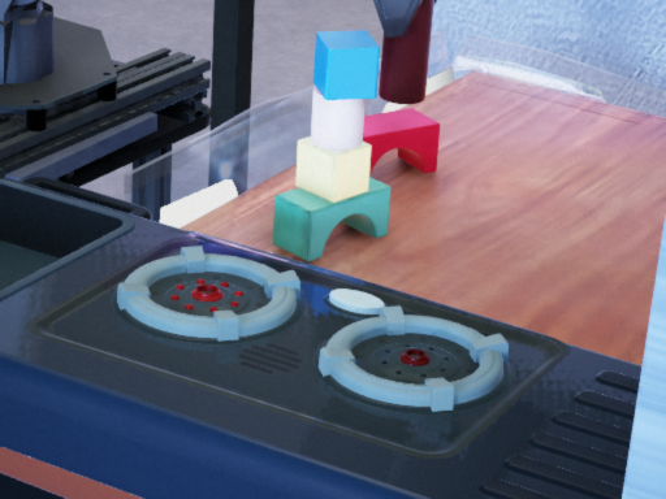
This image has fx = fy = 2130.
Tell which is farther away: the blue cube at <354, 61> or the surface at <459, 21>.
The surface at <459, 21>, it's more distant.
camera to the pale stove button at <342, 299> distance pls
Approximately 40.3 in.
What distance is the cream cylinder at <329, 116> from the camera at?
I'd estimate 45.3 in.
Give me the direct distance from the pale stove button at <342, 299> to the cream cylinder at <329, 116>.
~6.3 in
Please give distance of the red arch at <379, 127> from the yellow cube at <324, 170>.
That's roughly 4.6 in.
